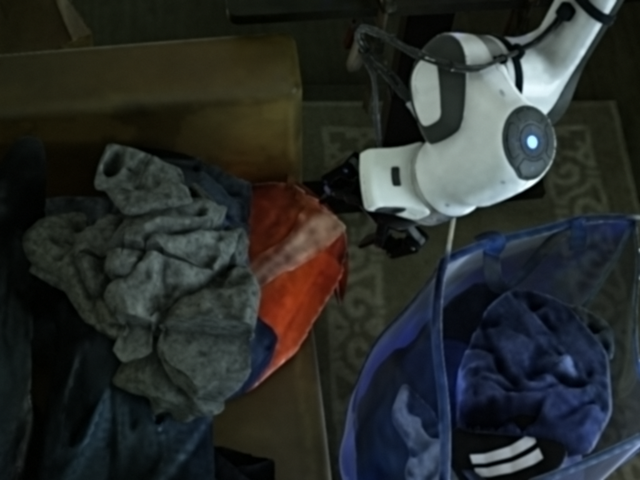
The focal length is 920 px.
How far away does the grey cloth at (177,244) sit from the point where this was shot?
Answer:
That's 0.96 m.
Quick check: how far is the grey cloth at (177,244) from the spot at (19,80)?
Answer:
roughly 0.39 m
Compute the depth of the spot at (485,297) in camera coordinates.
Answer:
That's 1.36 m.
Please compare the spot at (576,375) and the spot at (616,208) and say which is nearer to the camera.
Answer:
The nearer one is the spot at (576,375).
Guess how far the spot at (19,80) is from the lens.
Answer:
Roughly 1.19 m.
